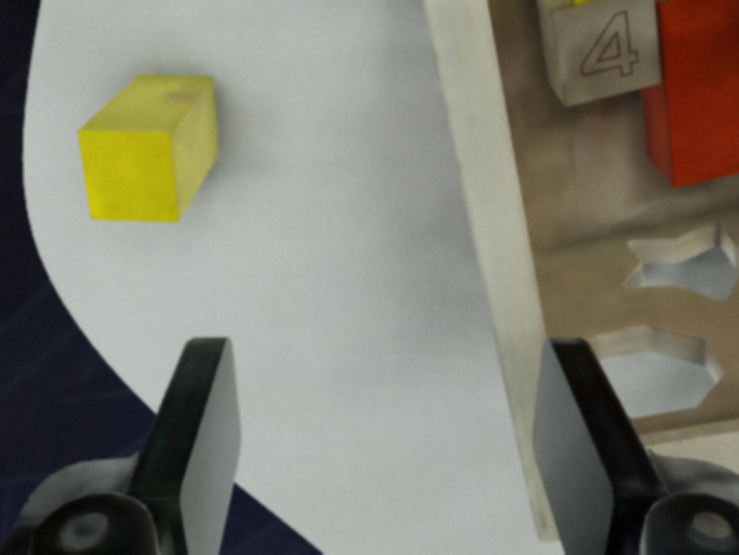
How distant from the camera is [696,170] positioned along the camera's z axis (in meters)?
0.237

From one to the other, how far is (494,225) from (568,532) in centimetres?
5.8

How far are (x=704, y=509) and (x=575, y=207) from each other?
0.210 metres

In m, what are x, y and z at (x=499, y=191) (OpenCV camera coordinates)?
(0.024, -0.016, 0.136)

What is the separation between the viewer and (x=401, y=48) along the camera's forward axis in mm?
264

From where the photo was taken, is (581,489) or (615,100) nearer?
(581,489)

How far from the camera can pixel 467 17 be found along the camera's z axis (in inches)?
4.78

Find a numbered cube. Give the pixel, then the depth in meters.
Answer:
(615, 63), 0.223 meters

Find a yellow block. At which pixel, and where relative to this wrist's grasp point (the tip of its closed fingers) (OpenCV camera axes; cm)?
(173, 122), offset (-6.3, -6.4, 10.4)

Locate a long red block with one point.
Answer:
(712, 67)

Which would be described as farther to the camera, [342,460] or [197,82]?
[342,460]

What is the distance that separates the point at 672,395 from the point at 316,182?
18.5cm

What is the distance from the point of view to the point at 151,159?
222 millimetres

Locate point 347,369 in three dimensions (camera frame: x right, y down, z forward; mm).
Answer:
(-10, 41, 332)

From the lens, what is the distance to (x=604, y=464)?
8.6 centimetres

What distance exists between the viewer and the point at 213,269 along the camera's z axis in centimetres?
31.0

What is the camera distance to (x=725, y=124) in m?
0.230

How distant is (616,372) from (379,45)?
6.87 inches

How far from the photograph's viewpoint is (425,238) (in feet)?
0.984

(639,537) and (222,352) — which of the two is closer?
(639,537)
